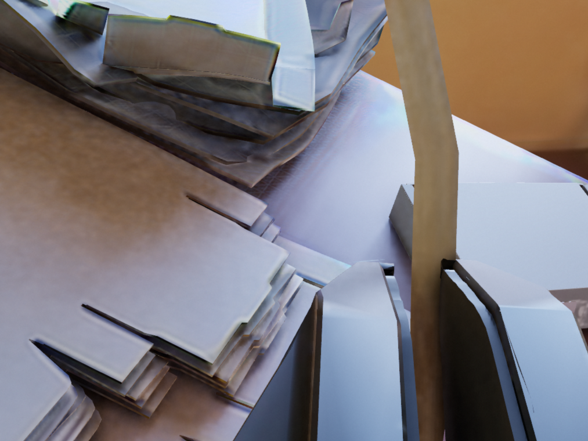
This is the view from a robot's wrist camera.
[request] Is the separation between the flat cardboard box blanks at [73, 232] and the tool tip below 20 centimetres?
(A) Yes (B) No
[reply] B
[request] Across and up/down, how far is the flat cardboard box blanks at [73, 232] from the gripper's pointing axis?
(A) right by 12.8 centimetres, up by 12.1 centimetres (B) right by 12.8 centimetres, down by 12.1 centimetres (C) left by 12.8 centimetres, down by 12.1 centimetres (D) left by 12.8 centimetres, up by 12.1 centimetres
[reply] C
